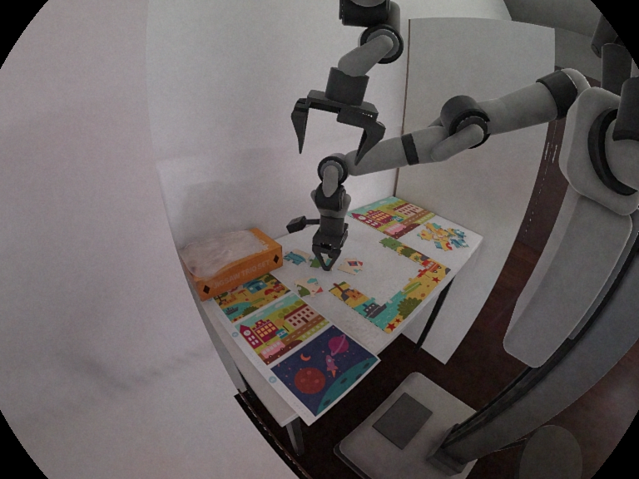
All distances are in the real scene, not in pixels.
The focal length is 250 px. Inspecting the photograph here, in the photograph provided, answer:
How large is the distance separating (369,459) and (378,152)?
3.000 ft

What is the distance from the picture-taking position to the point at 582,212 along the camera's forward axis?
17.6cm

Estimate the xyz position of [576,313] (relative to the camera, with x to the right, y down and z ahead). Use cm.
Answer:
(34.8, 10.1, 19.8)

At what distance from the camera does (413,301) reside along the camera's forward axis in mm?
527

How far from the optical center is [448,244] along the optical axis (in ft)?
2.439

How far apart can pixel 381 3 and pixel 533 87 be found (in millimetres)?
318

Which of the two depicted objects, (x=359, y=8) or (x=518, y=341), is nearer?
(x=359, y=8)

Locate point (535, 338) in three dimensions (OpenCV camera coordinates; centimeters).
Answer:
(32.6, 15.0, 25.5)

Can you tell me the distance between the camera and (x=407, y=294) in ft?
1.792

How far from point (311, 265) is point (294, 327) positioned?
201 millimetres

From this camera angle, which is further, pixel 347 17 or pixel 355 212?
pixel 355 212

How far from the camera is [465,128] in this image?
0.347 meters

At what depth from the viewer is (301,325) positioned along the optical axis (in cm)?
47.0

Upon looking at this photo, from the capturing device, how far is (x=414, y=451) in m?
0.601

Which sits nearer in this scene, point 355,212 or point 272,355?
point 272,355

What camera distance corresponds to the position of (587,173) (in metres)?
0.150

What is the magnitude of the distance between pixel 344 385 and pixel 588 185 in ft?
1.461
